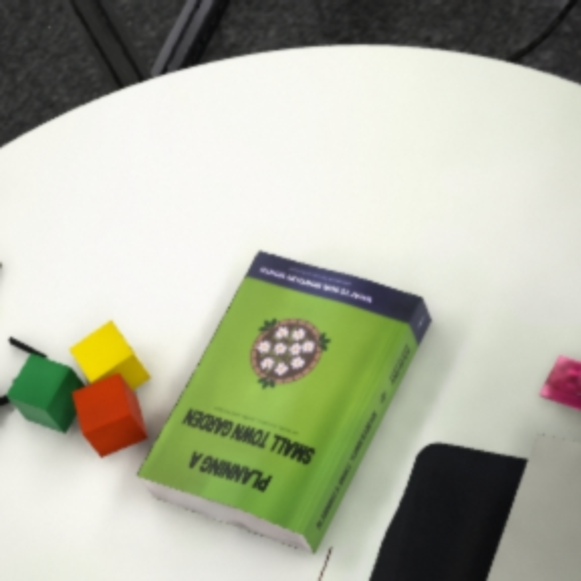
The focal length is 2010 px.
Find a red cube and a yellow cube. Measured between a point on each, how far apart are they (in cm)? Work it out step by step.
Red cube: at (115, 404), depth ≈ 188.5 cm
Yellow cube: at (107, 350), depth ≈ 192.1 cm
Difference across the image ≈ 5.1 cm
Depth difference = 192.1 - 188.5 = 3.6 cm
Straight-line distance = √(difference across the image² + depth difference²) = √(5.1² + 3.6²) = 6.2 cm
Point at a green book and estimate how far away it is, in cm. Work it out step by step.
Pixel: (331, 376)
Opposite edges: (222, 522), (345, 274)
Apparent span = √((345 - 222)² + (522 - 274)²) = 277 px
True span ≈ 25.9 cm
Distance = focal length · true span / apparent span = 2010 · 25.9 / 277 = 187.9 cm
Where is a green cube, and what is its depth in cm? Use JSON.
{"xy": [43, 378], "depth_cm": 192.7}
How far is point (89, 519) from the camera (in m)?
1.886
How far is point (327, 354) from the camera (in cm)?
184.5
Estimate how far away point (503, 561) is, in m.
1.682
